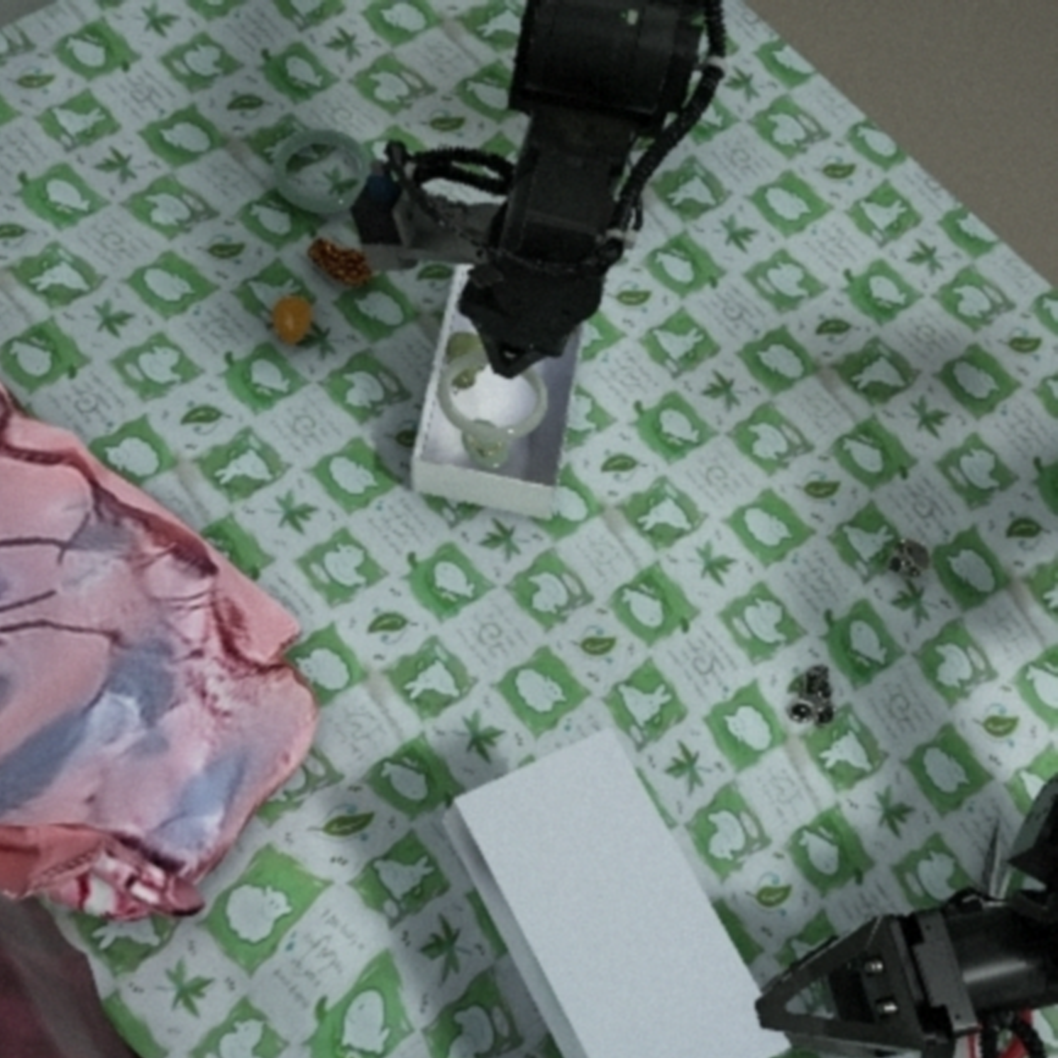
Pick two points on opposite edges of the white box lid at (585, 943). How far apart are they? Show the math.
Actual size: about 10.5 cm
Opposite edges: (523, 976), (700, 884)
Size in pixels = sqrt((700 - 523)^2 + (976 - 884)^2) = 199 px
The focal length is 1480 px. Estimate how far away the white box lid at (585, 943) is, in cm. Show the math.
Distance from the camera = focal length * actual size / size in pixels = 1480 * 10.5 / 199 = 78.1 cm
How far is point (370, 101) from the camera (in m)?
1.107
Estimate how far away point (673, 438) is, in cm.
102.1
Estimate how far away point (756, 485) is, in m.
1.011
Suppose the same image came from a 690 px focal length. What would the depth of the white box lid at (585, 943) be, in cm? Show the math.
Distance from the camera = focal length * actual size / size in pixels = 690 * 10.5 / 199 = 36.4 cm
